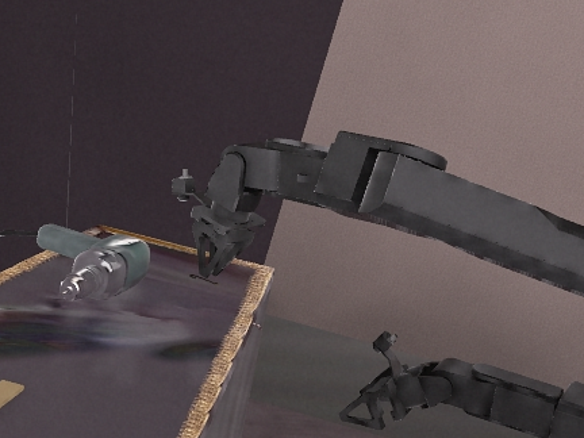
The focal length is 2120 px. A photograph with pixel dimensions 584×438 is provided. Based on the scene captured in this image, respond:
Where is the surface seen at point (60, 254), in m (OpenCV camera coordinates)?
(-0.337, 0.052, 3.075)

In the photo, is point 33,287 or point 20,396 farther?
point 33,287

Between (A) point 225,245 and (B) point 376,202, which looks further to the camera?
(A) point 225,245

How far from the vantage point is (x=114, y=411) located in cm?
248.7

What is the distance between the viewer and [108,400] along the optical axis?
8.264ft

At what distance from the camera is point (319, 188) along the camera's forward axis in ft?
9.374

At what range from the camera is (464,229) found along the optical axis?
2766 mm

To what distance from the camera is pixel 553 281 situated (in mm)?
2808

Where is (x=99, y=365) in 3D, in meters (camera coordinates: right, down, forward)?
(-0.240, 0.183, 2.635)

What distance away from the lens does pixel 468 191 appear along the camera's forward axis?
276.8cm

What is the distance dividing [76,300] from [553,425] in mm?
916

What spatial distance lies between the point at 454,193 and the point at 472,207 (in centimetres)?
2.9

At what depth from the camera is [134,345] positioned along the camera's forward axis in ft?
8.986

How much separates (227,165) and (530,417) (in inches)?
28.68

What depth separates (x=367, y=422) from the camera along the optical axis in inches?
136.23

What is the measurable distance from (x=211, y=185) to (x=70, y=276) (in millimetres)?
300

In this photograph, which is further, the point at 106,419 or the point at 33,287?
the point at 33,287

